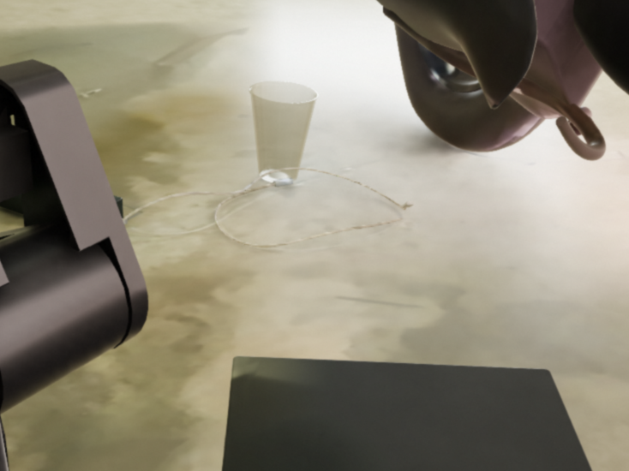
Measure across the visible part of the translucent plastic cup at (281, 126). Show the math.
Actual span ~ 7.1 cm
Edge pixels: (254, 129), (310, 123)
Span in the image = sqrt((310 - 254)**2 + (129 - 123)**2) = 56 px
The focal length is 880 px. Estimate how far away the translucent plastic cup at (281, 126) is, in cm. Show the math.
Depth = focal length * actual span / span in the image = 880 * 7.1 / 56 = 111.6 cm
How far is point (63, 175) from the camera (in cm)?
34.7
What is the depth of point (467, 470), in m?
0.52
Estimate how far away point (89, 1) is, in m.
1.92
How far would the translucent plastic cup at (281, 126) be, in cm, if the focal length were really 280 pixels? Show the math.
Depth = focal length * actual span / span in the image = 280 * 7.1 / 56 = 35.5 cm
